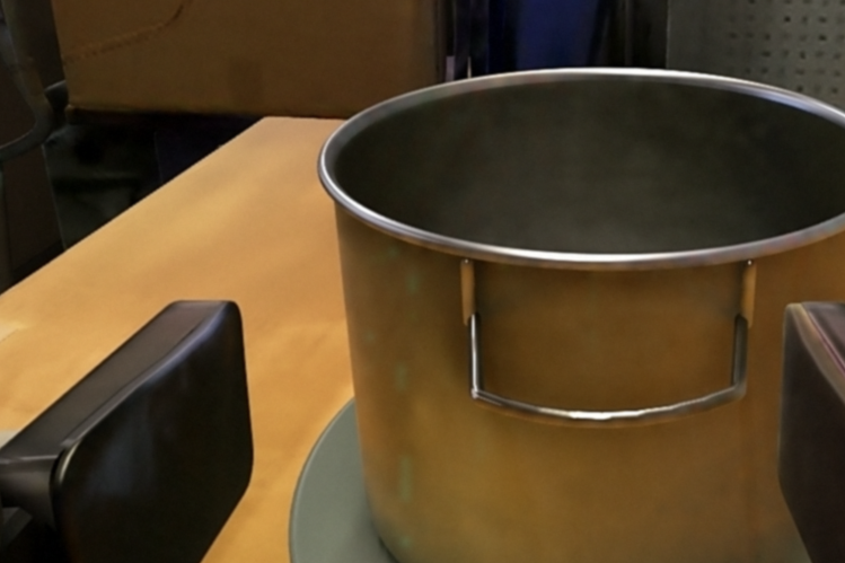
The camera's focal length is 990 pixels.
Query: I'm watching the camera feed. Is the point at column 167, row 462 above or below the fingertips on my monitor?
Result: In the photo, the point at column 167, row 462 is below the fingertips.
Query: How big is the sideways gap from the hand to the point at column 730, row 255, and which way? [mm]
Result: Roughly 26 millimetres right.
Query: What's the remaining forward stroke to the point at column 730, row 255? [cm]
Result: 1.5 centimetres from the fingertips.
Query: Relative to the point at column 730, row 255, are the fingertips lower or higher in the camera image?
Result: In the camera image, the fingertips appear lower than the point at column 730, row 255.
